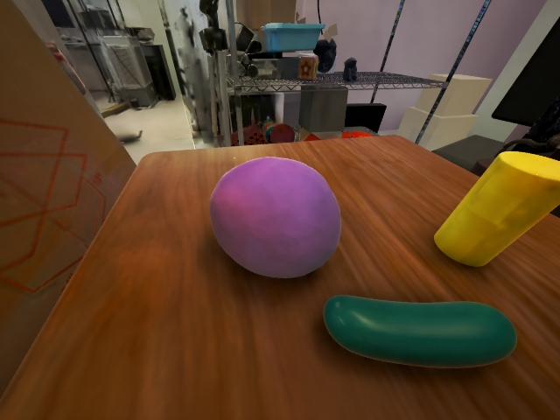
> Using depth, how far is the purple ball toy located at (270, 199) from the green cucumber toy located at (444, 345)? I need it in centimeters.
It's about 8.2 centimeters.
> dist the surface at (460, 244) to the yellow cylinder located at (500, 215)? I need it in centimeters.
It's about 2.5 centimeters.
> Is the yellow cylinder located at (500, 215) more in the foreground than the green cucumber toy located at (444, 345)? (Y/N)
N
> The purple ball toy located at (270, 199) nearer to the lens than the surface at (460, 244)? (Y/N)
Y
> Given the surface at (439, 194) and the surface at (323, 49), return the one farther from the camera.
The surface at (323, 49), I'd say.
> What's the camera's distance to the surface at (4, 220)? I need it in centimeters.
10.9 centimeters or so.
